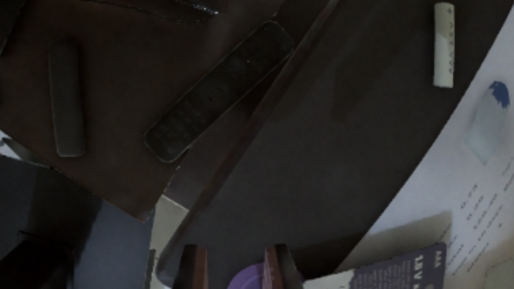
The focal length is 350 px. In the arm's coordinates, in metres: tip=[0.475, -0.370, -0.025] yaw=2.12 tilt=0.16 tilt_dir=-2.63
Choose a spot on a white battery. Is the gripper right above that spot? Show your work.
White battery: at (442, 69)
Spot straight below the gripper: (231, 212)
Offset right in the picture ≈ 0.104 m
Offset up in the picture ≈ 0.075 m
Picture right, in the arm's axes = (cos(yaw), sin(yaw)) = (cos(2.12), sin(2.12)) = (-0.522, 0.853)
Picture up, in the arm's axes = (-sin(yaw), cos(yaw)) = (-0.853, -0.522)
Move = offset right · picture right + offset up · picture up = 0.104 · (-0.522, 0.853) + 0.075 · (-0.853, -0.522) = (-0.118, 0.050) m
Target = tip + move = (0.475, -0.370) + (-0.118, 0.050) = (0.357, -0.320) m
Length of the move = √((-0.118)² + 0.050²) = 0.128 m
Lined up (within 0.02 m)? 0.128 ≥ 0.02, so no
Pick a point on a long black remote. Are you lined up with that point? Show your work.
Long black remote: at (222, 85)
Spot straight below the gripper: (231, 212)
Offset right in the picture ≈ -0.004 m
Offset up in the picture ≈ 0.060 m
Picture right, in the arm's axes = (cos(yaw), sin(yaw)) = (cos(2.12), sin(2.12)) = (-0.522, 0.853)
Picture up, in the arm's axes = (-sin(yaw), cos(yaw)) = (-0.853, -0.522)
Move = offset right · picture right + offset up · picture up = -0.004 · (-0.522, 0.853) + 0.060 · (-0.853, -0.522) = (-0.049, -0.035) m
Target = tip + move = (0.475, -0.370) + (-0.049, -0.035) = (0.426, -0.405) m
Length of the move = √((-0.049)² + (-0.035)²) = 0.060 m
Lined up (within 0.02 m)? 0.060 ≥ 0.02, so no
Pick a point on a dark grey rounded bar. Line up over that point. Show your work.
Dark grey rounded bar: at (66, 73)
Spot straight below the gripper: (231, 212)
Offset right in the picture ≈ -0.180 m
Offset up in the picture ≈ 0.079 m
Picture right, in the arm's axes = (cos(yaw), sin(yaw)) = (cos(2.12), sin(2.12)) = (-0.522, 0.853)
Picture up, in the arm's axes = (-sin(yaw), cos(yaw)) = (-0.853, -0.522)
Move = offset right · picture right + offset up · picture up = -0.180 · (-0.522, 0.853) + 0.079 · (-0.853, -0.522) = (0.027, -0.195) m
Target = tip + move = (0.475, -0.370) + (0.027, -0.195) = (0.502, -0.565) m
Length of the move = √(0.027² + (-0.195)²) = 0.197 m
Already lined up (within 0.02 m)? 0.197 ≥ 0.02, so no
